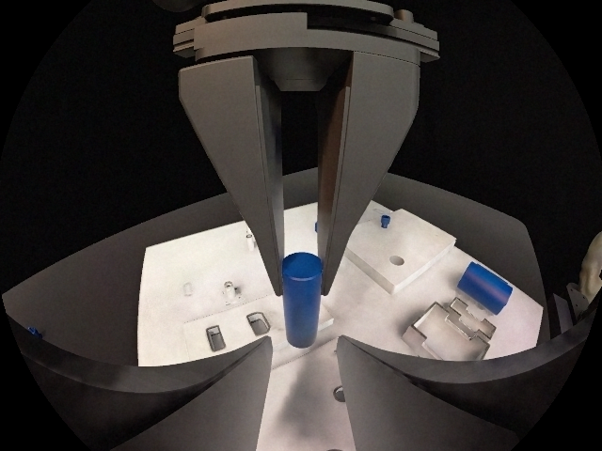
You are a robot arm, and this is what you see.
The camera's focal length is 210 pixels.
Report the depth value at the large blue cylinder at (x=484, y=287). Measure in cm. 14.4 cm
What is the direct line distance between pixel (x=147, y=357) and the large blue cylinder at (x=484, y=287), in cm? 30.8 cm
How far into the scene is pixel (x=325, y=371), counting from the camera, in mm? 116 mm
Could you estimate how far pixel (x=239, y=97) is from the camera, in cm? 4.3 cm
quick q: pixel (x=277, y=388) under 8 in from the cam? yes
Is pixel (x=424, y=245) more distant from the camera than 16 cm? yes
